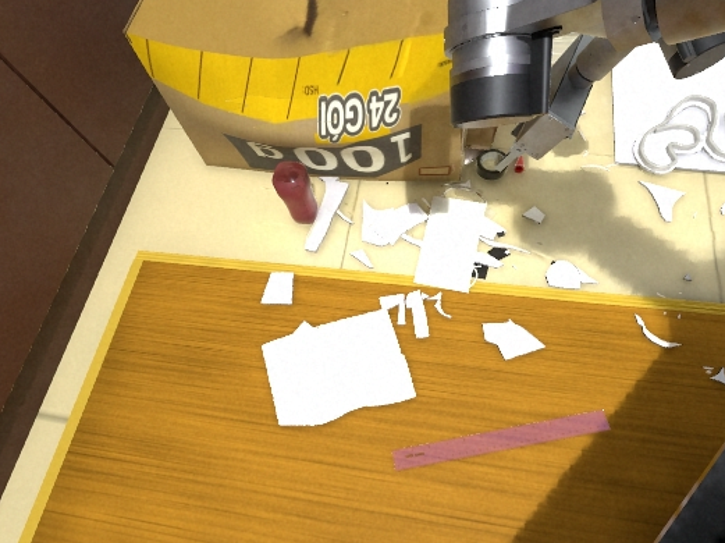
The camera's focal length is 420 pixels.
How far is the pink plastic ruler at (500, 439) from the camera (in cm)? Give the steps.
Actual span ≈ 30.9 cm
Edges: (393, 460), (606, 419)
Span in pixels = sqrt((606 - 393)^2 + (460 - 419)^2) = 217 px
Distance = focal length * actual span / span in pixels = 420 * 30.9 / 217 = 59.8 cm
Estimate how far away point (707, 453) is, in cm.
57.7
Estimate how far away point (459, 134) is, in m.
0.672
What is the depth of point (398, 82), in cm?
58.0
